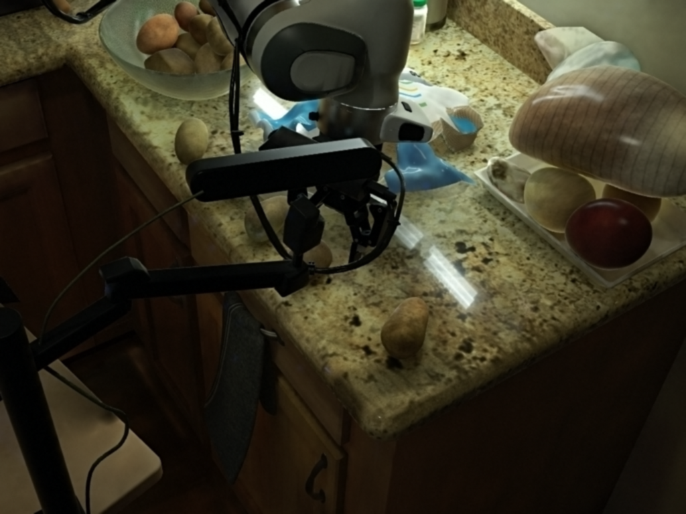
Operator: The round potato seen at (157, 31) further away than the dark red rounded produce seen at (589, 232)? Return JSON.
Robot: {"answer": true}
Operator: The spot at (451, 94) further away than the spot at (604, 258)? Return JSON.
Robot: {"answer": true}
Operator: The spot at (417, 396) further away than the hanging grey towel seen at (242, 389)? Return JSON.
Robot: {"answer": false}
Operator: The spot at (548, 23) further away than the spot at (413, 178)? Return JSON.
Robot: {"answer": true}
